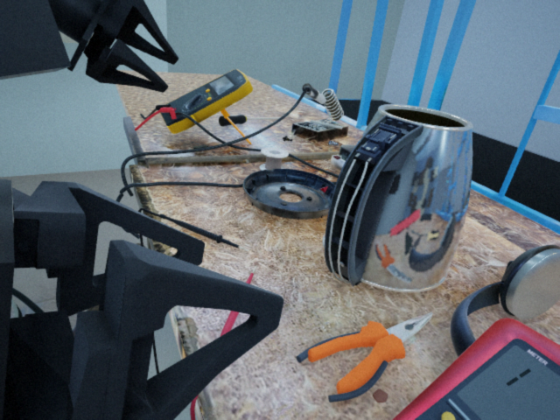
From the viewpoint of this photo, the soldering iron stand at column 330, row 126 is 97 centimetres away.
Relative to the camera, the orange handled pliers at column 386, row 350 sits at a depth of 34 centimetres.
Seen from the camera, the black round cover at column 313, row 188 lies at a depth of 67 centimetres.
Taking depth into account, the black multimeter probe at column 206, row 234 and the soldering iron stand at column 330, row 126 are 59 centimetres apart.
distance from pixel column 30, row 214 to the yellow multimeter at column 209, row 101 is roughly 68 centimetres
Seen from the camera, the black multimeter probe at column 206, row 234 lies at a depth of 49 centimetres.
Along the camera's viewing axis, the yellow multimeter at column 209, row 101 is 76 centimetres out.
